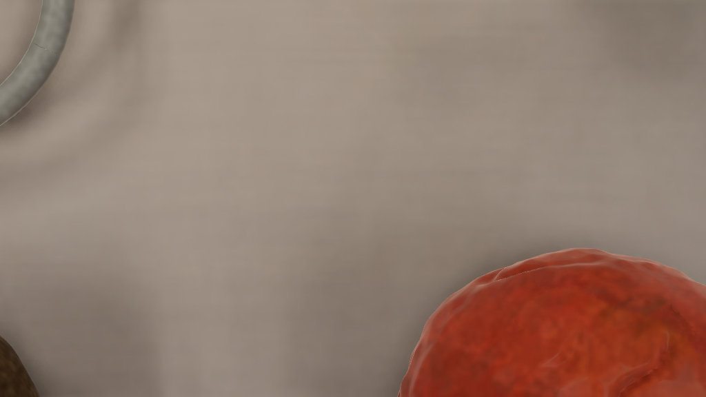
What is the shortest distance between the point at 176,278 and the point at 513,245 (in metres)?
0.082

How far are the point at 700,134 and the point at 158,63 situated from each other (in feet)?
0.445

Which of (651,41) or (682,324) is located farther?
(651,41)

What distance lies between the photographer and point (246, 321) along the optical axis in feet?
0.648

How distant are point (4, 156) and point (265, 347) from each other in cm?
7.7

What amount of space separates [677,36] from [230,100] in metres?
0.114

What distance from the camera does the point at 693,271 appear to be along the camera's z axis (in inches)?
8.07

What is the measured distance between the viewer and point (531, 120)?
207 mm

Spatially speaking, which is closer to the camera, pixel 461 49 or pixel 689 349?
pixel 689 349

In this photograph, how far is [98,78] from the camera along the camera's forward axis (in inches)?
7.93

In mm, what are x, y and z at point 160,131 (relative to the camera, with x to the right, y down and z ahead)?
(-47, -16, 201)

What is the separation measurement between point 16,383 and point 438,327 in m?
0.082

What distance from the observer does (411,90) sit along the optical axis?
0.206m

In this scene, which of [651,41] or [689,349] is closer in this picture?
[689,349]

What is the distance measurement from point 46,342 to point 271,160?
6.8cm

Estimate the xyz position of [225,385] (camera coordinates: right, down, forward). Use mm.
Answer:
(-30, 44, 196)

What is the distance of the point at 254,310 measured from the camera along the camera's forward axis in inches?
7.79

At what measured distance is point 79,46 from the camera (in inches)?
7.96

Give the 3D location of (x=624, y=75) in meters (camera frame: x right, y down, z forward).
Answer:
(0.068, -0.031, 0.209)

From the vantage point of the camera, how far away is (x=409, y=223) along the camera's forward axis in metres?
0.202

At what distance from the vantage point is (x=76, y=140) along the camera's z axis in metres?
0.200
